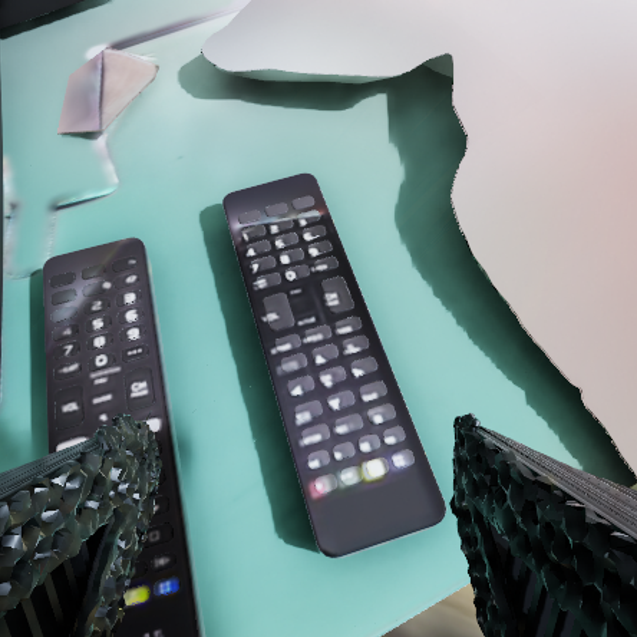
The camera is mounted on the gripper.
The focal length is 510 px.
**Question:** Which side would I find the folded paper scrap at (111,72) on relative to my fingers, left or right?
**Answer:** left

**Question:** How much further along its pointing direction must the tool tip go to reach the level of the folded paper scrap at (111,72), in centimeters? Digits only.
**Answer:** 25.7

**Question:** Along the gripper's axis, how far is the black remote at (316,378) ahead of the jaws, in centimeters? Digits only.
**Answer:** 8.5

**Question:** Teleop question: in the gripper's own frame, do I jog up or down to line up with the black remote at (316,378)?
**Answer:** down

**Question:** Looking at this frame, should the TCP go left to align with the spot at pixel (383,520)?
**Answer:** no

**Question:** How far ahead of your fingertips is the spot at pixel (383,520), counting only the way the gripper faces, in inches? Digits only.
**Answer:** 1.7

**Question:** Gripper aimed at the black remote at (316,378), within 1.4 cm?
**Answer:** no

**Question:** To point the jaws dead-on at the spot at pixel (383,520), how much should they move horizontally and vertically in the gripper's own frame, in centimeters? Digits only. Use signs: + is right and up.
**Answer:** (2.5, -6.2)

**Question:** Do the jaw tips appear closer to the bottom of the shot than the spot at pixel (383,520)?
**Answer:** no

